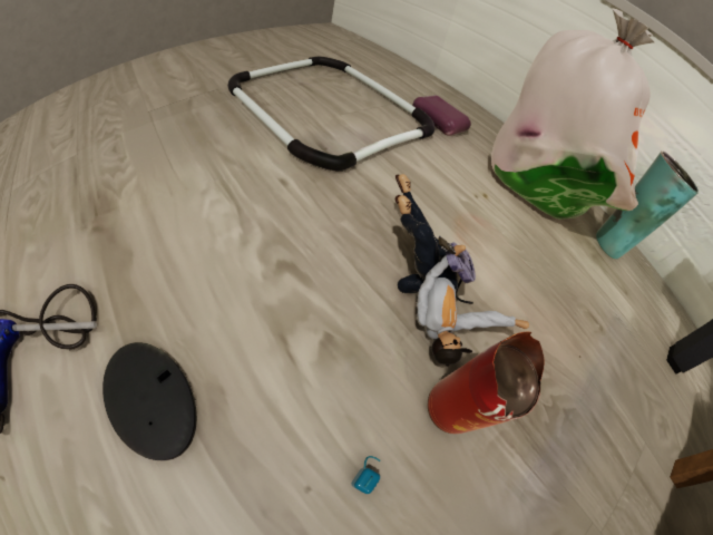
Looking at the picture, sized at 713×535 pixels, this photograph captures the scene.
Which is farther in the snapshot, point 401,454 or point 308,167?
point 308,167

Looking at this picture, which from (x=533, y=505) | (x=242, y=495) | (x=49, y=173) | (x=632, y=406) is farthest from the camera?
(x=49, y=173)

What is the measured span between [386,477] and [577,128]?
472mm

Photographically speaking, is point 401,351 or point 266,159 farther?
point 266,159

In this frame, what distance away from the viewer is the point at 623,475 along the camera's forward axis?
10.15 inches

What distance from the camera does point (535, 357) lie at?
0.707ft

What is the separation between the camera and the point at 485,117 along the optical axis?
66.0cm

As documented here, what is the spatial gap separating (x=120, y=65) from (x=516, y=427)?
1.126 meters

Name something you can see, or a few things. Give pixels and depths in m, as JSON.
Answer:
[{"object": "red cut can", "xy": [482, 402], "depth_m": 0.196}, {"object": "glue gun cable", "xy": [45, 307], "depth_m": 0.239}, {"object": "teal tumbler", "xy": [628, 226], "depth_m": 0.413}]

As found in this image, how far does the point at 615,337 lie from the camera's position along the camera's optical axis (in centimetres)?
37.6

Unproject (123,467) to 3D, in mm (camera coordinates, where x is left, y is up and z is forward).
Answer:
(210, -180, 203)

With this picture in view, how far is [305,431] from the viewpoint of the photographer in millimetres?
261

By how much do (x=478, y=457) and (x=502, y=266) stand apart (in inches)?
9.64

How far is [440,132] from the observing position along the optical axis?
573 mm

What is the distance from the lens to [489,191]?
19.50 inches

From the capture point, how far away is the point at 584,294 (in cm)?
40.9

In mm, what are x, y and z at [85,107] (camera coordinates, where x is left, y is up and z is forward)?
(593, 349, 482)

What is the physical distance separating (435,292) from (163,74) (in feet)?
2.489
